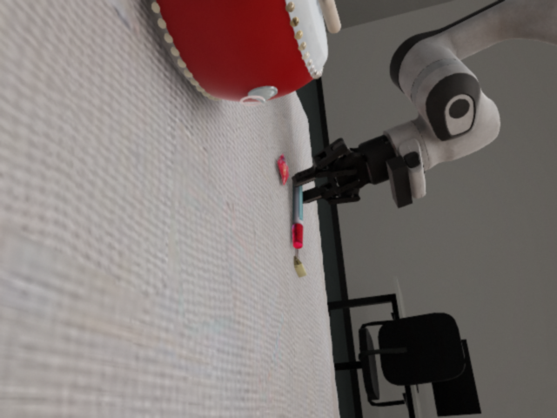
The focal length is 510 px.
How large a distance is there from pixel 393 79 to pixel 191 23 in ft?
1.75

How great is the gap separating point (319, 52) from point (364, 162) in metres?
0.40

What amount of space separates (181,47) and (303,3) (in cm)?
11.0

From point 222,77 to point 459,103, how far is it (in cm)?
44.2

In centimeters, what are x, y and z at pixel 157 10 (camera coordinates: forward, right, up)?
(42.3, -9.9, 16.4)

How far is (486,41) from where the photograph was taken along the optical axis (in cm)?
84.3

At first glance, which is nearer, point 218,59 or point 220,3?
point 220,3

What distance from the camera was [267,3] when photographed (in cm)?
40.5

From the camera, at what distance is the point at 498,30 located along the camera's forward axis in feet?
2.72

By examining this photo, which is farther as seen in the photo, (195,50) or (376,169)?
(376,169)

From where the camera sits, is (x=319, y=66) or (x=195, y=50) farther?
(x=319, y=66)

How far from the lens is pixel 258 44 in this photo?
42.7cm

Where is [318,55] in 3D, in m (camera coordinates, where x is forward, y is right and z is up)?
(0.471, 0.036, 0.141)

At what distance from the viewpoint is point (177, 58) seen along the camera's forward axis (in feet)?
1.51

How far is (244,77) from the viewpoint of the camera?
45.7 centimetres

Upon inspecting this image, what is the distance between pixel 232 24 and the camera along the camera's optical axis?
1.355 ft

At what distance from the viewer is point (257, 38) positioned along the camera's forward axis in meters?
0.42
